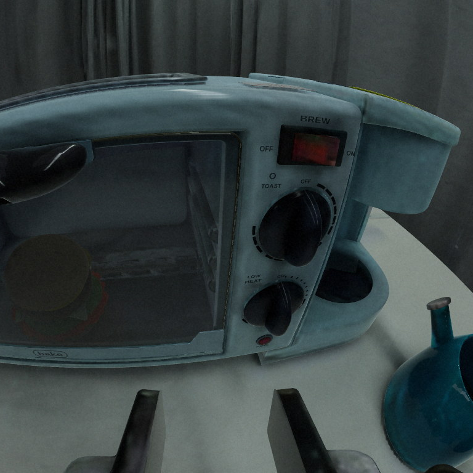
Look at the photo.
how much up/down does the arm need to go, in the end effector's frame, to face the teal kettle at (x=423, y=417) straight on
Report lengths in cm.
7.7 centimetres down

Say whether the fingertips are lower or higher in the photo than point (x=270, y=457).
higher

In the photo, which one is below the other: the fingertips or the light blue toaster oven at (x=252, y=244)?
the fingertips

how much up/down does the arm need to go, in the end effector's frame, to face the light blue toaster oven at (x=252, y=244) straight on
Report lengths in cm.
4.3 centimetres up

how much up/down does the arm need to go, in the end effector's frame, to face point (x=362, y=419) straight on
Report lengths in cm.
10.3 centimetres down

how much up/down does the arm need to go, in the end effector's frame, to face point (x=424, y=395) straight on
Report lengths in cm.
6.5 centimetres down

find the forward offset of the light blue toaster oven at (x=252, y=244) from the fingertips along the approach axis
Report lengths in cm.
approx. 5.7 centimetres

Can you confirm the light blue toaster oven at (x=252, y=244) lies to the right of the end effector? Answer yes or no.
yes

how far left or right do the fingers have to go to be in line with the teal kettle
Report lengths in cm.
15.1 centimetres right

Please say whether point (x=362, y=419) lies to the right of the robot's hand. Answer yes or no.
yes

